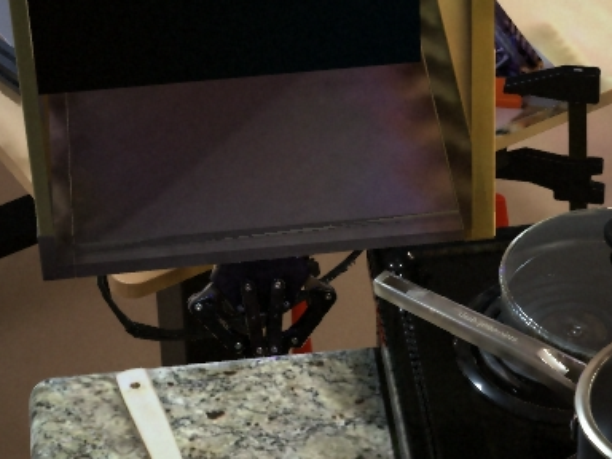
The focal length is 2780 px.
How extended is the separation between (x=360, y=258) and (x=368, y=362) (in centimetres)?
145.9

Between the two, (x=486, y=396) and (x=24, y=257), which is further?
(x=24, y=257)

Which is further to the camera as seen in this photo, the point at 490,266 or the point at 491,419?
the point at 490,266

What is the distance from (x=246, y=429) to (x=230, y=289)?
175mm

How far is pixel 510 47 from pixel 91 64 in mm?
1314

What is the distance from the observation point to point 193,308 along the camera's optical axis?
7.696ft

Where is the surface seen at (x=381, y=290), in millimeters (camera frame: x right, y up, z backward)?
(57, -46, -2077)

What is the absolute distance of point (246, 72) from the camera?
1.39m

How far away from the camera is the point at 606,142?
3.91 meters

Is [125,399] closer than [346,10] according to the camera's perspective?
No

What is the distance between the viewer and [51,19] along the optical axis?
4.467 ft

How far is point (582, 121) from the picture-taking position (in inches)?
103.71

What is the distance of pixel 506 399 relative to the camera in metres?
2.14

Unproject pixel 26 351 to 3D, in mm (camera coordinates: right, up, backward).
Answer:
(-362, -158, -3606)

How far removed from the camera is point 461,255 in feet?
7.51

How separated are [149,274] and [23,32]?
1116 millimetres

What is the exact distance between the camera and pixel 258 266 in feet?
7.70
